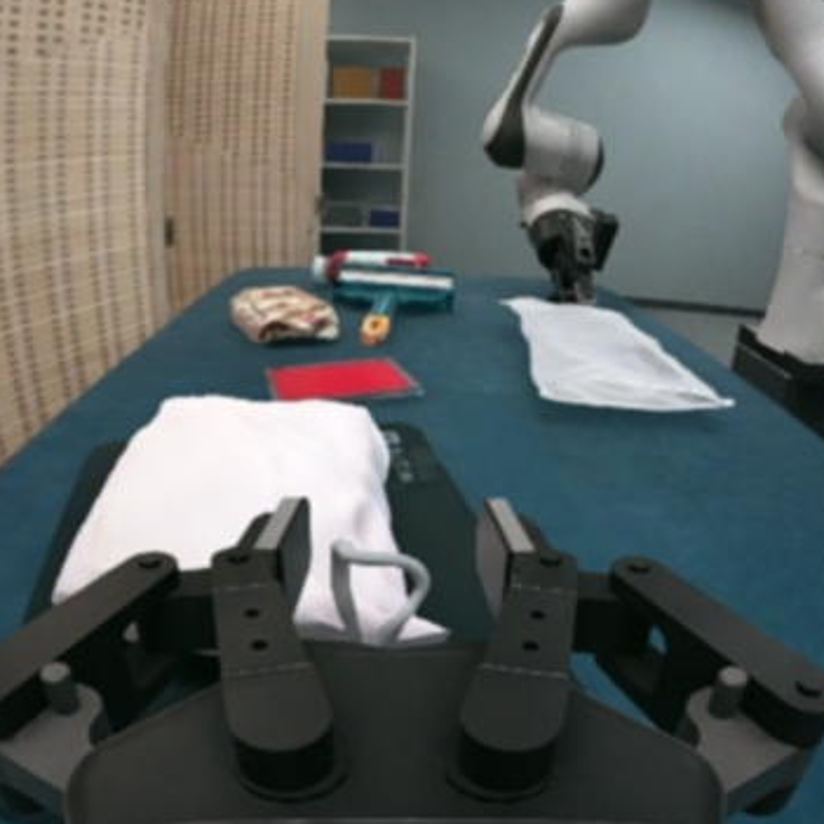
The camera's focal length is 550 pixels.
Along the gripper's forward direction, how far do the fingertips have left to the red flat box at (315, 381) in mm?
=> 335 mm.
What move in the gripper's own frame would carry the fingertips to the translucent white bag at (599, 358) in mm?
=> Right 184 mm, then up 16 mm, then forward 326 mm.
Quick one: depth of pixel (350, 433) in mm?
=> 333 mm.
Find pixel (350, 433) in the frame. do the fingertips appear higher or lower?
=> Lower.
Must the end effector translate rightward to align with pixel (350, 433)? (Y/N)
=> N.
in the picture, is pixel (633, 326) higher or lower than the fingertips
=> Higher.
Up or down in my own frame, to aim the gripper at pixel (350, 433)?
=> Down.
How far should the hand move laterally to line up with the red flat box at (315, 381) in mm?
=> Left 70 mm.
